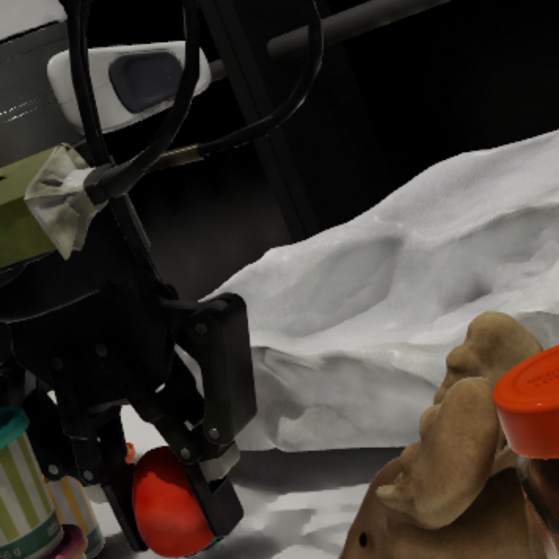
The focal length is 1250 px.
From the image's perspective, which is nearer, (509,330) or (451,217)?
(509,330)

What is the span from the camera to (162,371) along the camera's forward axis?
1.763ft

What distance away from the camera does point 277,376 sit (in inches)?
23.06

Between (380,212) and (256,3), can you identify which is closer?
(380,212)

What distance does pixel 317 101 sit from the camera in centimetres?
173.4

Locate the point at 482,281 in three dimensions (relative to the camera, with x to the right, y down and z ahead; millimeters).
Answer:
(125, 2, 771)

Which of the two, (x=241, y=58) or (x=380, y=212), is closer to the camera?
(x=380, y=212)

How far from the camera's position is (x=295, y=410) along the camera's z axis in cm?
59.4

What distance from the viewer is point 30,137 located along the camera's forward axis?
0.49m

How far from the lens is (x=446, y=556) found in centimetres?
42.4

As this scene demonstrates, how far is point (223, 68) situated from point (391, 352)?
1.25 m

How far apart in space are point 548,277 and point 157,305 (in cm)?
16.7

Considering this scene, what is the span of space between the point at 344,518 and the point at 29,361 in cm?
15.8

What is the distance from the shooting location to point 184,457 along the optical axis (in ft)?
1.75

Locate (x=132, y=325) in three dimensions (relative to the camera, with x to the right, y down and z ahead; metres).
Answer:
(-0.062, 0.019, 0.524)

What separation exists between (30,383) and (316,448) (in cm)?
13.7

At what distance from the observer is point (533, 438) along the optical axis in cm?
31.1
